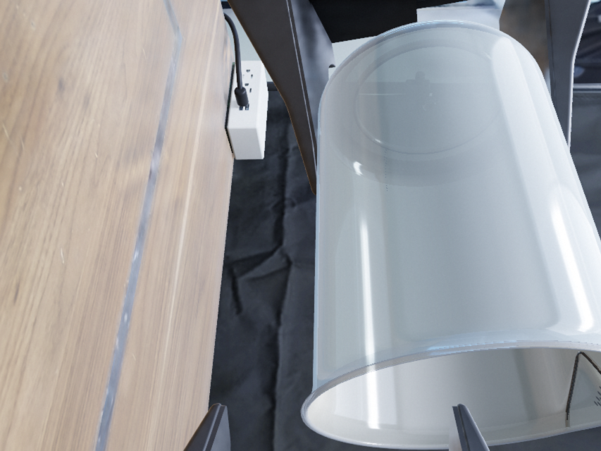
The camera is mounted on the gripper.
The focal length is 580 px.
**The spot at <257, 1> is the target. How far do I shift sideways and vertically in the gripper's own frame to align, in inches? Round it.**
Shift 1 in left and 3 in up.

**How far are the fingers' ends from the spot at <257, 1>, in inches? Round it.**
Around 5 in, I'd say.

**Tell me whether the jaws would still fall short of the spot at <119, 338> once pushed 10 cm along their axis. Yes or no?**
Yes

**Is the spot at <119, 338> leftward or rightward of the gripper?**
Pretty sure it's left.

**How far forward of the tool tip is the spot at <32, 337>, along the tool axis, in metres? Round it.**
About 0.17 m.

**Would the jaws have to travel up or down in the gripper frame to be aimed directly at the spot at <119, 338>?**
Move the gripper down.

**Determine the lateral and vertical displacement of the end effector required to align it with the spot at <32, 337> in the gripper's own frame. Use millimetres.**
You'd move 170 mm left and 85 mm down.

